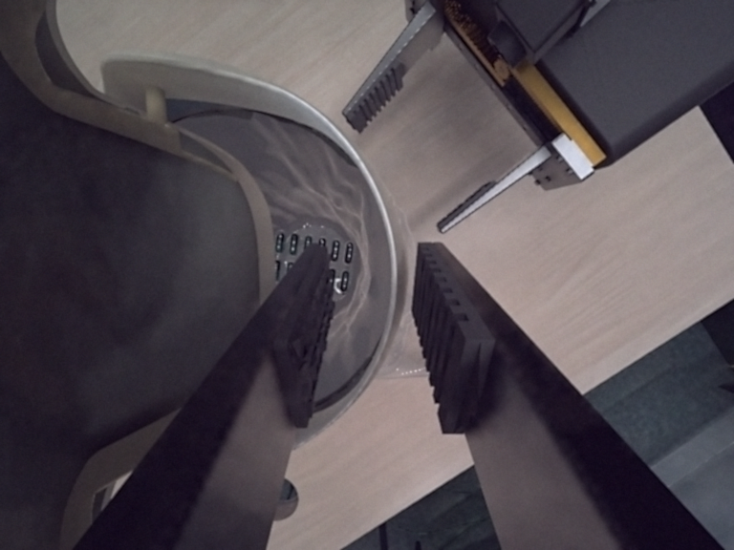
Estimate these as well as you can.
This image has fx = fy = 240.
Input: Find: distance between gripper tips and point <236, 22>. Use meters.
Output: 0.303 meters
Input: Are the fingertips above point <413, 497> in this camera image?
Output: yes
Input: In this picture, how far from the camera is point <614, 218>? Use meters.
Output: 0.225 meters
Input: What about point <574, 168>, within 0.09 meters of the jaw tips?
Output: no
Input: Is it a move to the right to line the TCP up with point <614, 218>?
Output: yes
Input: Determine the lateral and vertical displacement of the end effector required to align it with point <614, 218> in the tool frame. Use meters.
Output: 0.231 meters to the right / 0.025 meters down
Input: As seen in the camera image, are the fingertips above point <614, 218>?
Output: no
